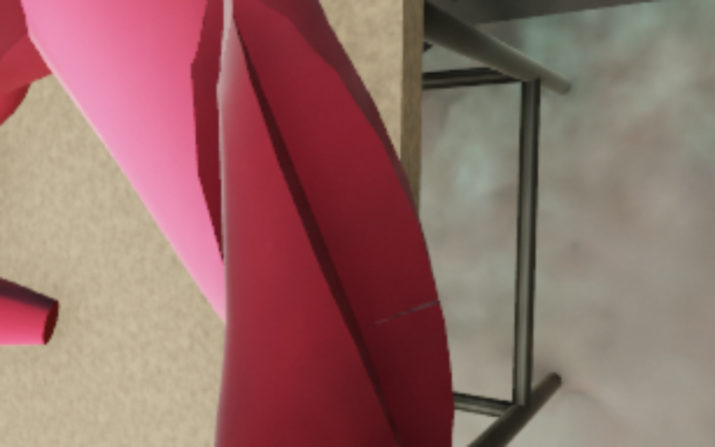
### Tell me the depth offset from pixel [140, 147] to pixel [532, 96]. (in m) Tell me briefly.
Approximately 0.327 m.

### Tell me the depth offset from pixel [294, 338] to pixel [434, 8]. (in m) Tell me briefly.
Approximately 0.163 m.

### Estimate the camera's range to pixel [355, 222]. (in m) Tell me briefly.
0.121 m, roughly.

### How far away from the viewer does pixel [161, 82] sit (m)? Answer in a sentence.
The camera is 0.117 m from pixel [161, 82].

### At what distance from the camera does pixel [166, 222] appear (m)? Tell me briefly.
About 0.118 m.

### Measure pixel [355, 222] to pixel [434, 8], straight line. (in m) Tell me briefly.
Estimated: 0.172 m.

